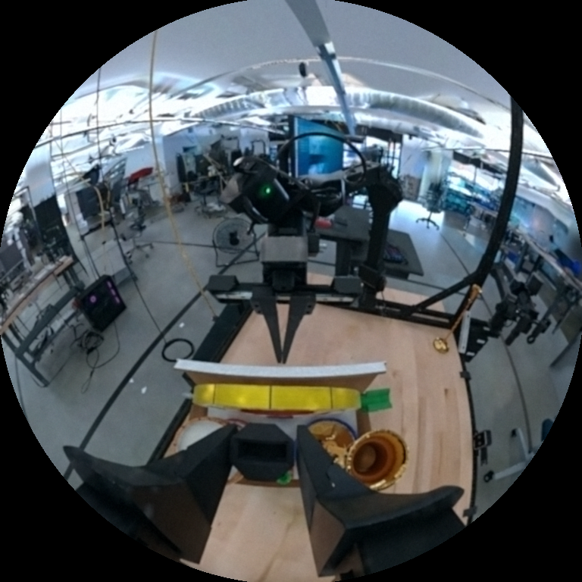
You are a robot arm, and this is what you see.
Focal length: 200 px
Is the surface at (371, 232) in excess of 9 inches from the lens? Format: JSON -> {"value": true}
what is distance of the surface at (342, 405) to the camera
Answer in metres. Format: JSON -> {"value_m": 0.099}
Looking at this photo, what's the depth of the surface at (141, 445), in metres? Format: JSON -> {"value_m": 0.800}
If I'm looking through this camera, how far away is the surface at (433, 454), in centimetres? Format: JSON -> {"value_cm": 27.4}
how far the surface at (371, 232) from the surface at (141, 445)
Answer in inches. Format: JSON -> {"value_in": 67.6}
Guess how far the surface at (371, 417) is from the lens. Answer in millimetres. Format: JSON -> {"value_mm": 381}
